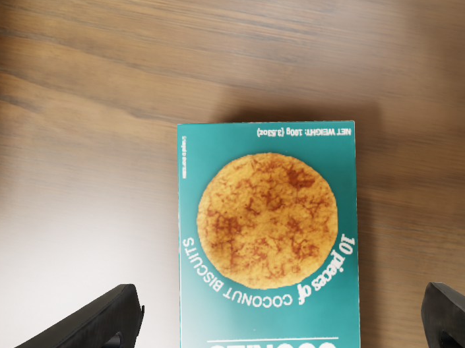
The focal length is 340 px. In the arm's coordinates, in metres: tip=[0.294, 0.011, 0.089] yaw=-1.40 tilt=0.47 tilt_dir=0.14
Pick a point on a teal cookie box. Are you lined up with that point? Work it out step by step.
Teal cookie box: pixel (293, 186)
Where the gripper would land: (279, 267)
Gap right in the image: about 0.006 m
Gap up in the image: about 0.034 m
Image right, in the arm's axes = (cos(yaw), sin(yaw)) = (cos(-1.40), sin(-1.40)) = (0.170, -0.985)
Image up, in the arm's axes = (-sin(yaw), cos(yaw)) = (0.985, 0.170)
Move = gap right * image right + gap up * image up = 0.006 * (0.170, -0.985) + 0.034 * (0.985, 0.170) = (0.035, 0.000) m
Target = tip + move = (0.294, 0.011) + (0.035, 0.000) = (0.329, 0.011) m
Length of the move = sqrt(0.035^2 + 0.000^2) = 0.035 m
Lined up (within 0.02 m)? 0.035 >= 0.02, so no
